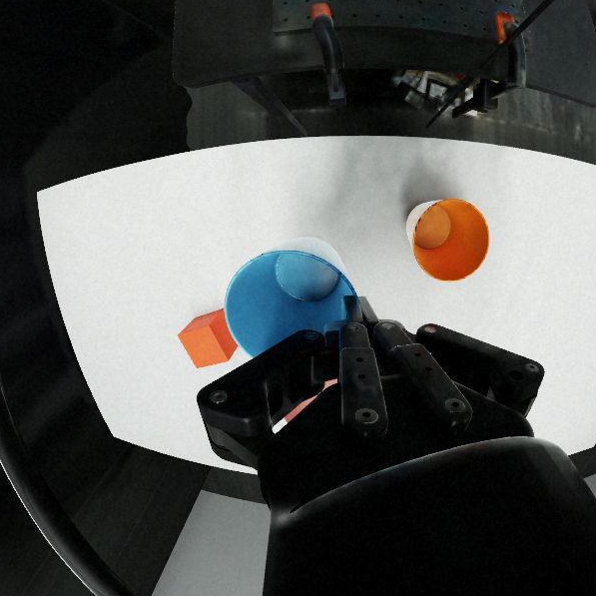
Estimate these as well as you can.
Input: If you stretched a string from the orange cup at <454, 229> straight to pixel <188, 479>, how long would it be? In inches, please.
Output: 67.1 inches.
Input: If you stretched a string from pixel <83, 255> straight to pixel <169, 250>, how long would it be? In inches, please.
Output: 7.4 inches.
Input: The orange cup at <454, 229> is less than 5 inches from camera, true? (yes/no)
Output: No.
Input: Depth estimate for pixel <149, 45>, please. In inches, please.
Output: 29.6 inches.
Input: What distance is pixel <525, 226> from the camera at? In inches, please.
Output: 11.5 inches.
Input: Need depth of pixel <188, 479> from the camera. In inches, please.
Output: 53.8 inches.
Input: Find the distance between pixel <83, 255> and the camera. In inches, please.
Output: 16.2 inches.
